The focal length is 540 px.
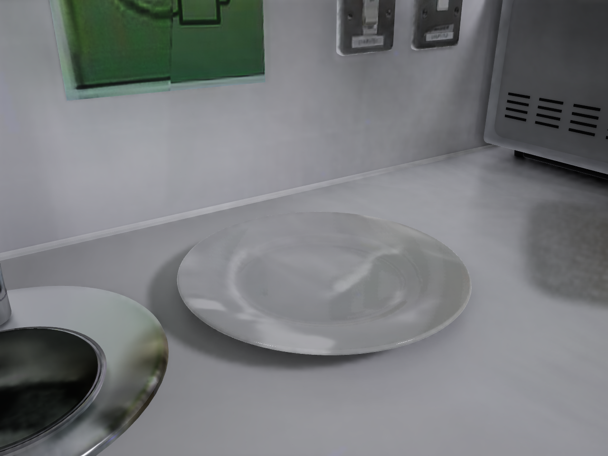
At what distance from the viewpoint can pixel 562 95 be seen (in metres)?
0.706

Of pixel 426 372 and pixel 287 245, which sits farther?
pixel 287 245

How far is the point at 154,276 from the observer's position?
47.6 centimetres

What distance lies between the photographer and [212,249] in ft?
1.570

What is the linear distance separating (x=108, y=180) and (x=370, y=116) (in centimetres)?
34.4

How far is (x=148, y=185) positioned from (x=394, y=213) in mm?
271

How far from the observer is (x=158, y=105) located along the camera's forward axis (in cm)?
54.5

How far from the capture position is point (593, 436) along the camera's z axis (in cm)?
30.7

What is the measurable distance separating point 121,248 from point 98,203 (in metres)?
0.055

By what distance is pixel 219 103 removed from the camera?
1.910 feet

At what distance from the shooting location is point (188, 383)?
0.347 m

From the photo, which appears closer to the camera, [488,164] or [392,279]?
[392,279]

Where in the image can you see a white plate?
[274, 296]

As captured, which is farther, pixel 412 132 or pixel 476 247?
pixel 412 132

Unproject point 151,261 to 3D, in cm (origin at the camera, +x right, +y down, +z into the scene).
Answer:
(-14.1, 3.1, 50.3)

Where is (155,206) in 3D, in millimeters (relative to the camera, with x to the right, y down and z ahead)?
(-159, -23, 579)

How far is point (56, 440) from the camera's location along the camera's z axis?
297 millimetres

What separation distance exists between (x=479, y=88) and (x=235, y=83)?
1.362 feet
